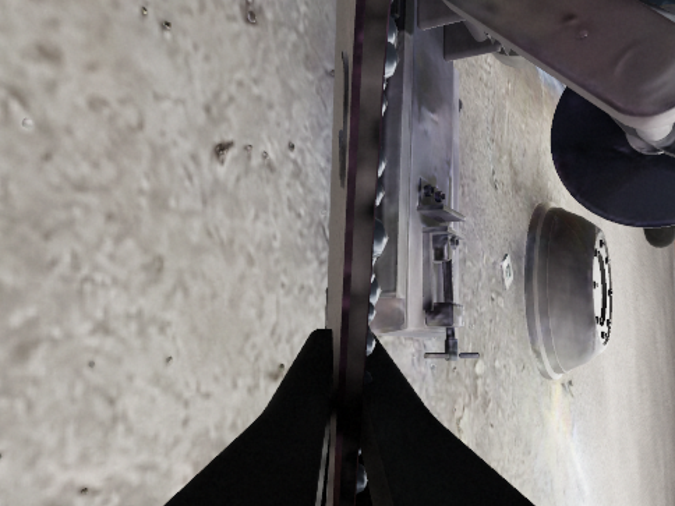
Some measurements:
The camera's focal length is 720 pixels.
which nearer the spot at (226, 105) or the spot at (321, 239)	the spot at (226, 105)
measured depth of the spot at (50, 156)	0.662 m
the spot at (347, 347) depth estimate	0.086 m
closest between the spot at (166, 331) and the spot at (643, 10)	the spot at (166, 331)
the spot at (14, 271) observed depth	0.619 m
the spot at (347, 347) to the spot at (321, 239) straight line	1.012 m
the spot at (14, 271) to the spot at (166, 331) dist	0.203 m
